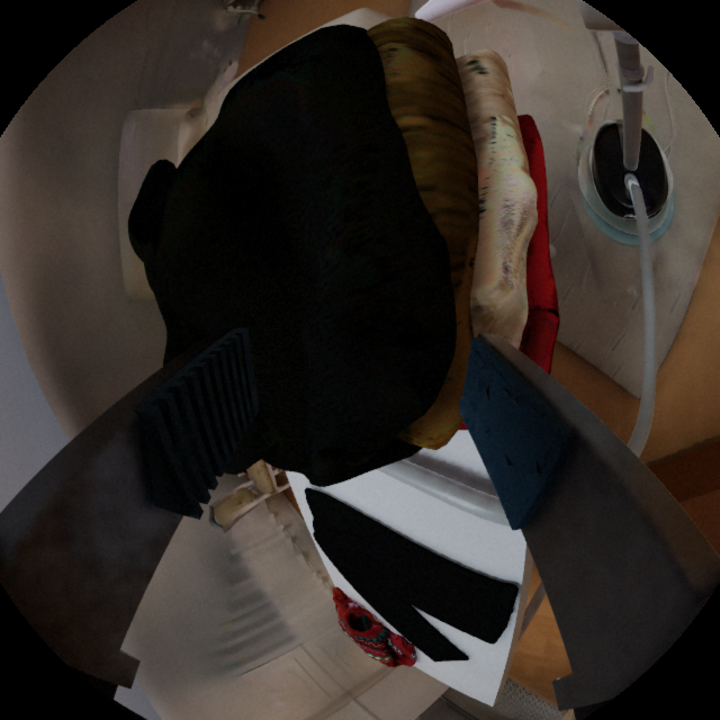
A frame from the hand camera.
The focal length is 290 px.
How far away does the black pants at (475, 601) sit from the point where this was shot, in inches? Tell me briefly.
Roughly 11.2 in.
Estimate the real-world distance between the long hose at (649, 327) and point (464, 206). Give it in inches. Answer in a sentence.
I get 18.8 in.
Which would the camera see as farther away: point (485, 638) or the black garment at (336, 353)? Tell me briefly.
Farther: point (485, 638)
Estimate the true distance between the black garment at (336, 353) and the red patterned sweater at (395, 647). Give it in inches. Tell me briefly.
roughly 35.6 in
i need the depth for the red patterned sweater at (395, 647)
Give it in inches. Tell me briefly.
Around 20.4 in.
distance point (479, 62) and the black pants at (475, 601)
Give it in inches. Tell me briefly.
roughly 21.0 in
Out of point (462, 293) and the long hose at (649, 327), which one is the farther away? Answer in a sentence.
The long hose at (649, 327), it's more distant.
